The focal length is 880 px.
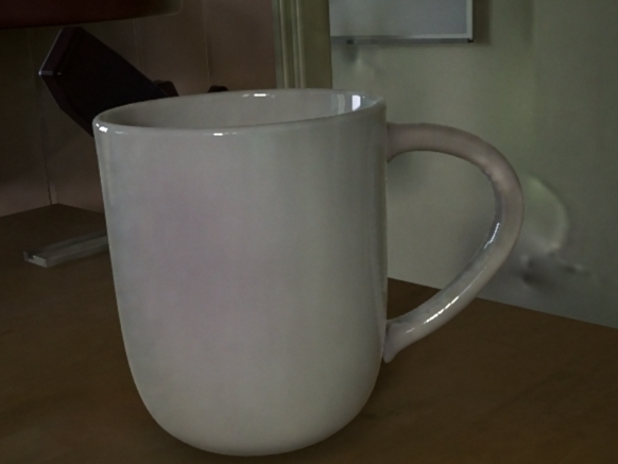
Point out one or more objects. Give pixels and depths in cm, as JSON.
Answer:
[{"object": "white mug", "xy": [233, 265], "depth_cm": 22.0}]

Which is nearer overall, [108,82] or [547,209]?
[108,82]

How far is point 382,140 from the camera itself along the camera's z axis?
9.47 inches

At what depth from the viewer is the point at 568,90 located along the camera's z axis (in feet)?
5.25

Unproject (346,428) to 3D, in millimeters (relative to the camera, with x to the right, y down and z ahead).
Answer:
(11, 59, 264)

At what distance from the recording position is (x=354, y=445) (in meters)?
0.25

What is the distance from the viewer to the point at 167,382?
238 millimetres

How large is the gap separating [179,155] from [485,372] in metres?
0.14

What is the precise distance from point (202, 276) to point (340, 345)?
0.04 m

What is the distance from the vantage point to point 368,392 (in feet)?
0.85

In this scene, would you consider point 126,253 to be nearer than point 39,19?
Yes

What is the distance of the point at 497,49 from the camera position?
167.7 cm

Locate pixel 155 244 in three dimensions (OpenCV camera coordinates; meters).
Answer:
(-0.040, 0.003, 0.225)

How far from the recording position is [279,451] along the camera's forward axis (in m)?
0.25

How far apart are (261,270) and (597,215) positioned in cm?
149.6

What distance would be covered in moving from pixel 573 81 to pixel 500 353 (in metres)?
1.38

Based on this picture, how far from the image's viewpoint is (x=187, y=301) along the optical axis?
0.23 metres

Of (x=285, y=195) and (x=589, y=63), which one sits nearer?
(x=285, y=195)
